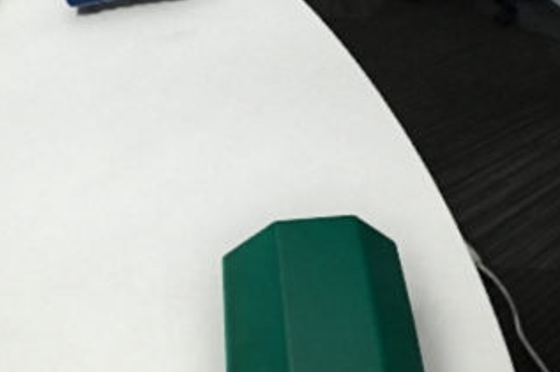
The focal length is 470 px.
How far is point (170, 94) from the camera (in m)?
0.17
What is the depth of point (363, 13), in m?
1.36
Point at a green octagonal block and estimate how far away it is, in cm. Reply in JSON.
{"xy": [297, 297], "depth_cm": 7.8}
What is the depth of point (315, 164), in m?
0.14
